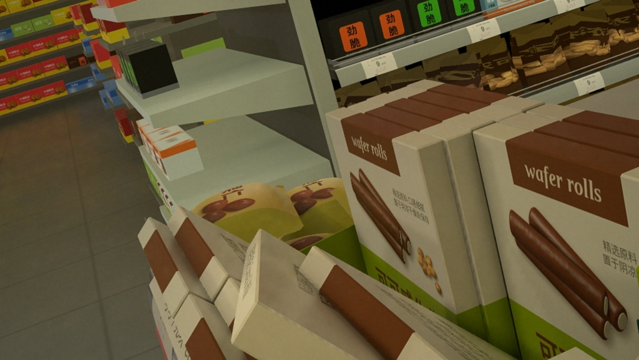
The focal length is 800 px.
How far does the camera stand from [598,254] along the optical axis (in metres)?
0.23

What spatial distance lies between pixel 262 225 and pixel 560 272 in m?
0.19

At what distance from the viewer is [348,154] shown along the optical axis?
1.166 ft

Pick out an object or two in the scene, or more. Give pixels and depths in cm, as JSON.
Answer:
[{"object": "wafer box", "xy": [467, 167], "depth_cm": 28.3}]

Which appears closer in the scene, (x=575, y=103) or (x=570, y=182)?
(x=570, y=182)

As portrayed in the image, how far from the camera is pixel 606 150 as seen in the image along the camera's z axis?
22.8 cm

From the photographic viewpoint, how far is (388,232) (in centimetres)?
33.9

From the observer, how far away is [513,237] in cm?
27.7

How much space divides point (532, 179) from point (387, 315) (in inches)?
2.89

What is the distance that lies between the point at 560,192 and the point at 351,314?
73 mm

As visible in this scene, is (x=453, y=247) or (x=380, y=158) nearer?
(x=453, y=247)

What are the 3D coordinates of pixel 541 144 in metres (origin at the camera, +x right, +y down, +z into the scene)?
(0.068, -0.011, 0.246)

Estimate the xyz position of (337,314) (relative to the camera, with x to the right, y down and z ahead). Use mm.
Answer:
(5, 38, 228)

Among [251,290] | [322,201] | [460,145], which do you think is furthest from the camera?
[322,201]

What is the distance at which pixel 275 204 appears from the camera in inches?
16.96

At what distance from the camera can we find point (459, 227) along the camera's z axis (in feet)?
0.95

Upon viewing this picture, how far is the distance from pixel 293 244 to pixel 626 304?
0.23 meters

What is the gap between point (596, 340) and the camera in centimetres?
24.7
